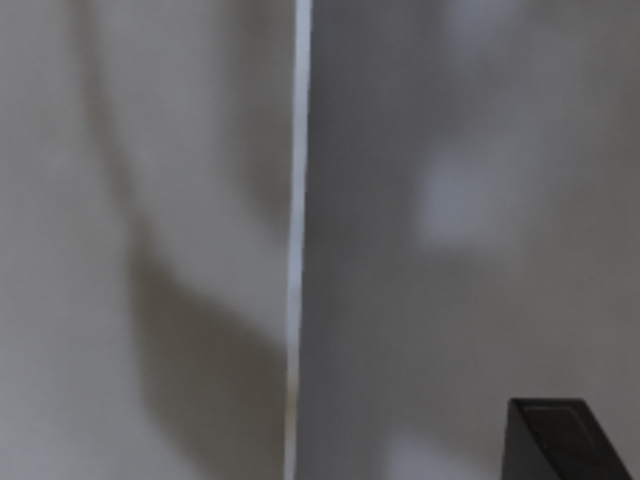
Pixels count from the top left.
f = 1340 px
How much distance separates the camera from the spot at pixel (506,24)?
17.2 centimeters
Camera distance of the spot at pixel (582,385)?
18.9 centimeters
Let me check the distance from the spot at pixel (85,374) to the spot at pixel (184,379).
4.1 centimeters
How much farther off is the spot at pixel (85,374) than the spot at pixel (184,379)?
3.5 centimeters
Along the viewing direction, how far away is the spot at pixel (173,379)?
19.0 centimeters
